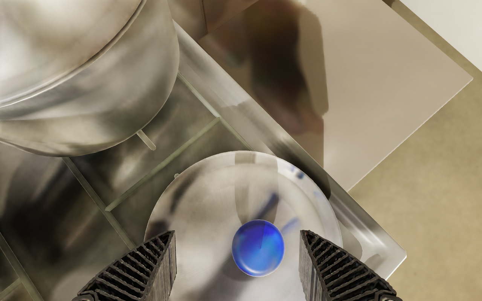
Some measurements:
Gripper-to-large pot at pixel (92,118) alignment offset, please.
11.2 centimetres left / 5.0 centimetres up

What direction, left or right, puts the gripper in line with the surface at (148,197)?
left

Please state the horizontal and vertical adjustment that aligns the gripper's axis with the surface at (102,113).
10.5 centimetres left / 5.3 centimetres up

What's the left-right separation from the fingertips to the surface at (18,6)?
12.4 centimetres left

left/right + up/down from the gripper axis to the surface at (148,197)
9.7 centimetres left / 4.7 centimetres down

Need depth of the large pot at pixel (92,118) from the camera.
22.1 centimetres

